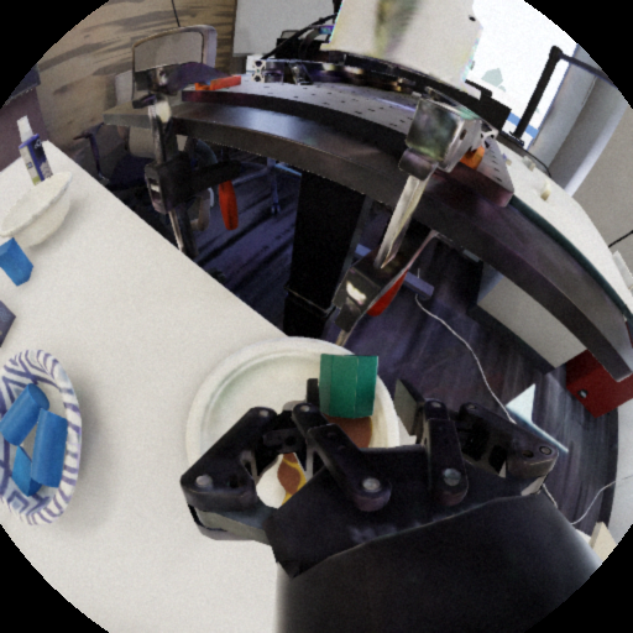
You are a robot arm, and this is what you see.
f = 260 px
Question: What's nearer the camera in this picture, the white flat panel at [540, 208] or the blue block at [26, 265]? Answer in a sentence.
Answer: Of the two, the white flat panel at [540, 208] and the blue block at [26, 265], the one nearest the camera is the white flat panel.

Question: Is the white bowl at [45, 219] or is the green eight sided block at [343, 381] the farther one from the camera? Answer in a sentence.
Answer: Of the white bowl at [45, 219] and the green eight sided block at [343, 381], the more remote from the camera is the white bowl.

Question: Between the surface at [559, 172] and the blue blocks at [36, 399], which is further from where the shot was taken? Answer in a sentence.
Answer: Comparing the surface at [559, 172] and the blue blocks at [36, 399], the more distant object is the surface at [559, 172].

